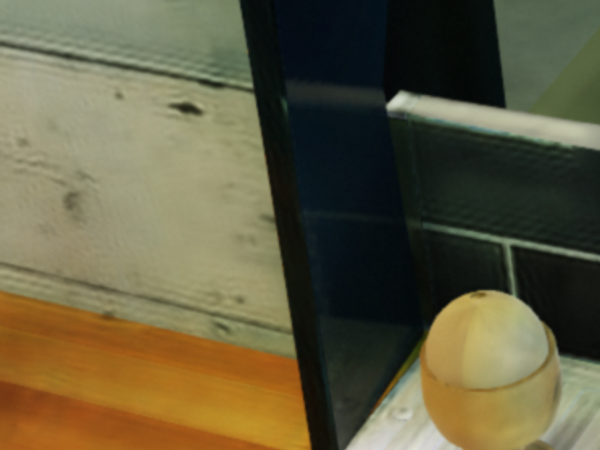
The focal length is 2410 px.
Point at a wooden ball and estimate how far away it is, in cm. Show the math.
Pixel: (497, 342)
Edge pixels: (427, 339), (546, 339)
Size in the image = 546 − 427 = 119 px
True size ≈ 4.0 cm
Depth = focal length × true size ÷ size in the image = 2410 × 4.0 ÷ 119 = 81.0 cm
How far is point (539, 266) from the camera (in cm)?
88.0
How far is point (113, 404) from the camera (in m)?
0.911
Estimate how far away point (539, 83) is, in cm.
211.1
